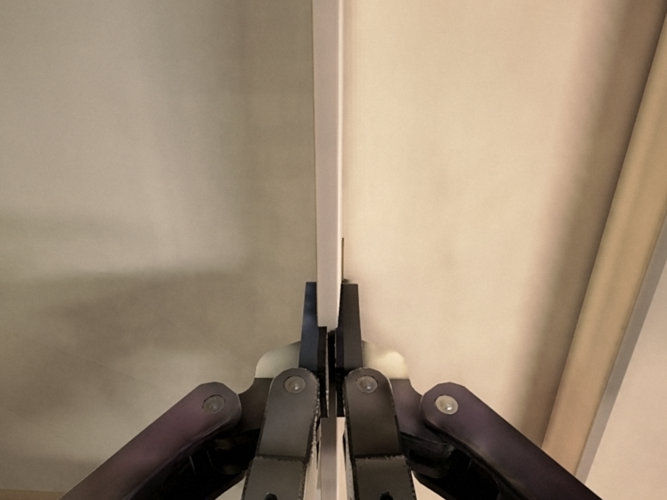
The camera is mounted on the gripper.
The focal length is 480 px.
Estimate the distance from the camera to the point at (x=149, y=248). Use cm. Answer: 21
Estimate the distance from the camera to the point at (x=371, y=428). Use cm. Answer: 11
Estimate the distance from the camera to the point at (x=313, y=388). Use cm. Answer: 11
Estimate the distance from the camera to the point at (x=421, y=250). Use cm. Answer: 15
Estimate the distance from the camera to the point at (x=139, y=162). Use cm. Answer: 19
